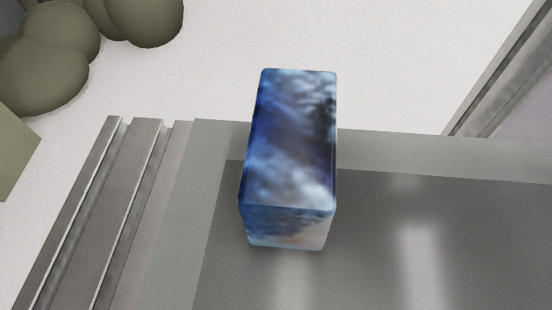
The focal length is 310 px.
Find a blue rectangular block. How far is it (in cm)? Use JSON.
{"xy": [276, 165], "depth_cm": 12.8}
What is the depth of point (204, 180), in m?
0.18
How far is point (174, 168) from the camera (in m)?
0.19
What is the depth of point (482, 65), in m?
1.34
